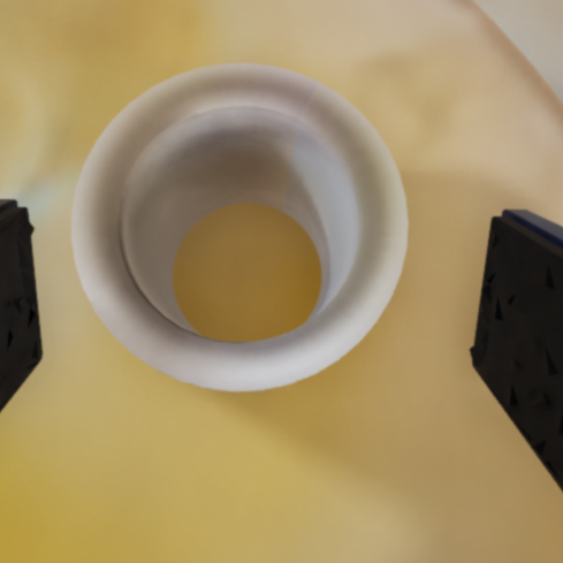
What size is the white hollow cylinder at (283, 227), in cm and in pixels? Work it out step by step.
Actual size ≈ 4.2 cm
Endpoints: (71, 227), (407, 227)
Size in the image = 407 - 71 = 336 px
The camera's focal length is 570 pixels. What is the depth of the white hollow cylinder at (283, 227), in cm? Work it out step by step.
Depth = focal length * actual size / size in the image = 570 * 4.2 / 336 = 7.1 cm
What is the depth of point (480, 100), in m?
0.127
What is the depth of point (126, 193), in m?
0.074
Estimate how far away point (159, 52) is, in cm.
12.7
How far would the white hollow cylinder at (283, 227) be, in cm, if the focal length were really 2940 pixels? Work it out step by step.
Depth = focal length * actual size / size in the image = 2940 * 4.2 / 336 = 36.8 cm
